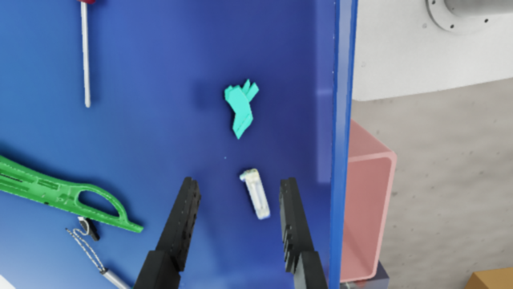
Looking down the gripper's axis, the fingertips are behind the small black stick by 5.0 centimeters.
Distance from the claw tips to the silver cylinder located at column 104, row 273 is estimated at 26.4 centimeters.
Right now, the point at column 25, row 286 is 36.5 centimeters from the gripper tips.
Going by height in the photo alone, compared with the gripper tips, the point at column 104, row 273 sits lower.
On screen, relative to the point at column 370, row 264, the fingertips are higher.
